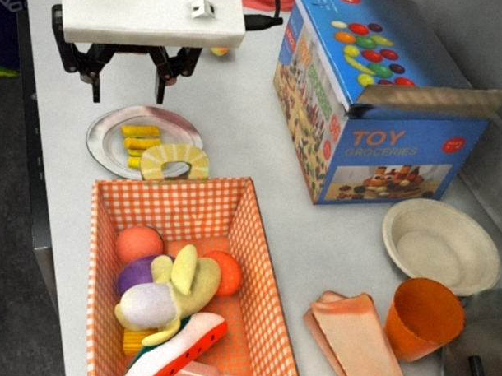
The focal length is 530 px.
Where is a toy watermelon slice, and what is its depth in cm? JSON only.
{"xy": [157, 359], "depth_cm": 49.2}
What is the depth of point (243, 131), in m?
0.82
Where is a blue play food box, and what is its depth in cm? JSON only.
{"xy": [402, 104], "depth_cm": 61.9}
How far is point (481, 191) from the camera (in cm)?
80.1
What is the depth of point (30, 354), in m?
1.43
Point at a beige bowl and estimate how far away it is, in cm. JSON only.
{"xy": [426, 237], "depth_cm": 73.5}
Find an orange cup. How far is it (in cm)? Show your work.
Location: (414, 336)
Edge pixels: (403, 281), (437, 348)
Apparent span = sqrt((437 - 403)^2 + (348 - 281)^2) = 75 px
Real span ≈ 7.8 cm
Distance = focal length * real span / apparent span = 530 * 7.8 / 75 = 55.1 cm
